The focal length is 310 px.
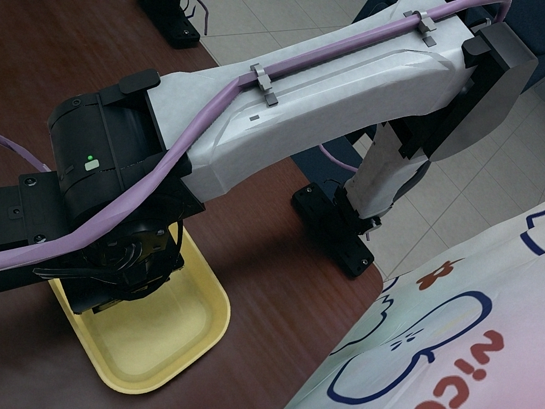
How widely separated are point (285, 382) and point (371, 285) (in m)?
0.253

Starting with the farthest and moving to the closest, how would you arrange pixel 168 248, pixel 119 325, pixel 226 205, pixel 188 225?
pixel 226 205, pixel 188 225, pixel 119 325, pixel 168 248

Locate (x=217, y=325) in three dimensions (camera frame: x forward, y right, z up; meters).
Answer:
(0.422, -0.074, -0.166)

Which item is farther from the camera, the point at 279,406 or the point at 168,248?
the point at 279,406

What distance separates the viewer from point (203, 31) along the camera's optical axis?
1960 mm

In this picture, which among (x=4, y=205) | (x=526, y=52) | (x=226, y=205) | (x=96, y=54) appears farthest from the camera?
(x=96, y=54)

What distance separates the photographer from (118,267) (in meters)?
0.173

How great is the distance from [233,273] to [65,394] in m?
0.246

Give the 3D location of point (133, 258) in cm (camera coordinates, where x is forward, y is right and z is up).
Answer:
(17.3, -7.6, -3.0)

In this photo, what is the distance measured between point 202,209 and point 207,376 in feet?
1.069

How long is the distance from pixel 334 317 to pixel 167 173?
1.564 feet

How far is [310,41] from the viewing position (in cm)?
17.3

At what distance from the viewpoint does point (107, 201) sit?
146mm

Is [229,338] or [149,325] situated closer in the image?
[149,325]

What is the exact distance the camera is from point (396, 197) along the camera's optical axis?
2.951 ft

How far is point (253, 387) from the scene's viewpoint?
17.21 inches

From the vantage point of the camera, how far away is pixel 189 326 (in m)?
0.442

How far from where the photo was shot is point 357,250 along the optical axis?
23.21 inches

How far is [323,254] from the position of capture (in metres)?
0.593

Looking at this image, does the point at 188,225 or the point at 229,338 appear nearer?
the point at 229,338

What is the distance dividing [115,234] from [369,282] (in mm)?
544

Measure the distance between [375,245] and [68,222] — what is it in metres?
1.679

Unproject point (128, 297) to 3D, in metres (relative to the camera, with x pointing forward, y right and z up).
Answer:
(0.285, -0.130, -0.085)
